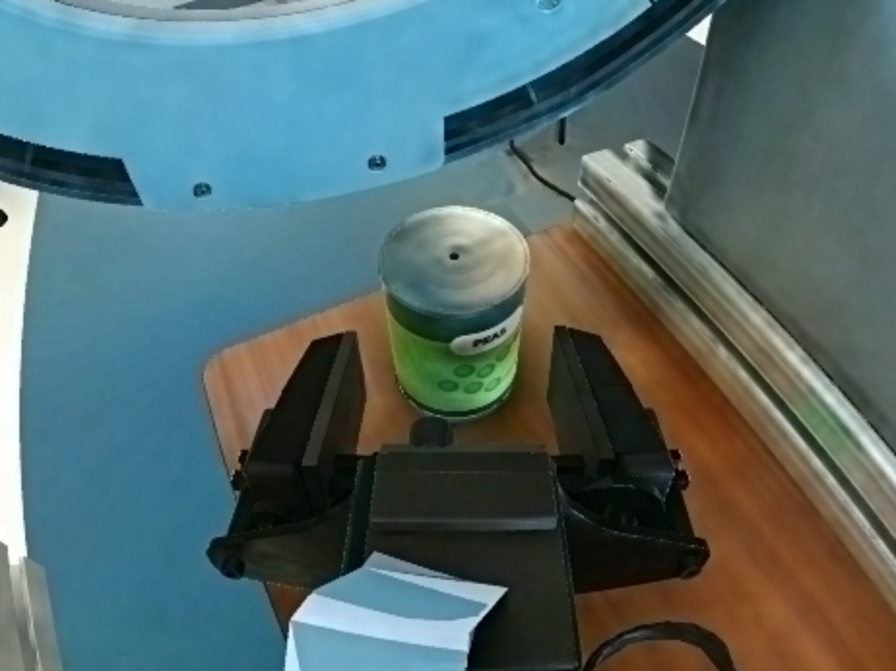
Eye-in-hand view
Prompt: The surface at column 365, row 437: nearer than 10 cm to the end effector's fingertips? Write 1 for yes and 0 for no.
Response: 1

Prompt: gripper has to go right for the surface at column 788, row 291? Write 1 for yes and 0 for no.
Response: 1

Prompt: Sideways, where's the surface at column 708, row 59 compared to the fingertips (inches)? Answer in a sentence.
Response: The left-right offset of the surface at column 708, row 59 with respect to the end effector is 3.0 in to the right.

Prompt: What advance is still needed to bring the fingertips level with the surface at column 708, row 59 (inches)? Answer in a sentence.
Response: To be level with the surface at column 708, row 59, the gripper must still advance 2.0 in.

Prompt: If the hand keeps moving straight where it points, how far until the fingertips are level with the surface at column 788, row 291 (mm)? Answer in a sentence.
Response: The axial distance from the jaws to the surface at column 788, row 291 is 14 mm.

